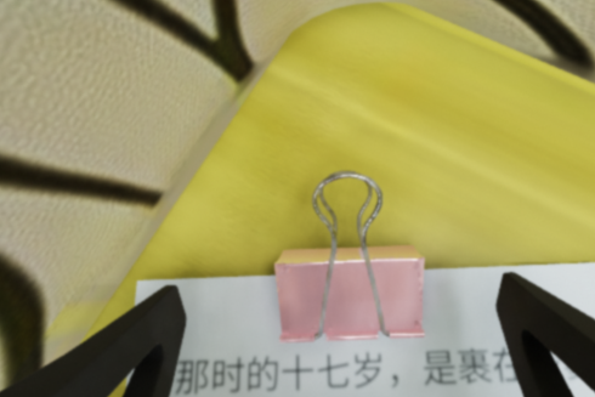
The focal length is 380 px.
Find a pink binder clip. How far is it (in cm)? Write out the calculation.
Position in the image: (309, 305)
Opposite edges: (279, 258), (418, 252)
Span in the image = sqrt((418 - 279)^2 + (258 - 252)^2) = 139 px
Actual span: about 4.9 cm
Depth = focal length * actual span / span in the image = 380 * 4.9 / 139 = 13.4 cm
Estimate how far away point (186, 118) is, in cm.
14.0
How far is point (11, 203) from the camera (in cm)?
8.6
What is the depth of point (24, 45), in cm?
7.2
